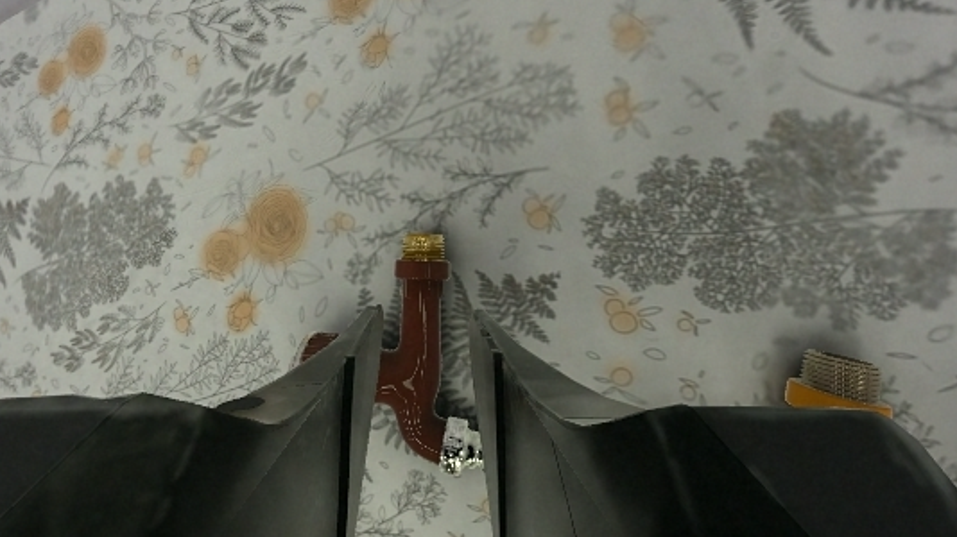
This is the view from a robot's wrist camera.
Q1. How far does the arm still need to advance before the fingertips are even with pixel (642, 308)? In centimetres, please.
A1. 2.2 cm.

Q2. How far forward is pixel (545, 83), measured from the fingertips along where the gripper points? In centimetres, please.
A2. 11.4 cm.

Q3. What's the along-axis gap between the gripper tips and pixel (72, 192)? In centimetres, please.
A3. 14.9 cm.

Q4. what sideways move puts the gripper in line with pixel (545, 83)? In centimetres, please.
A4. Right 5.9 cm.

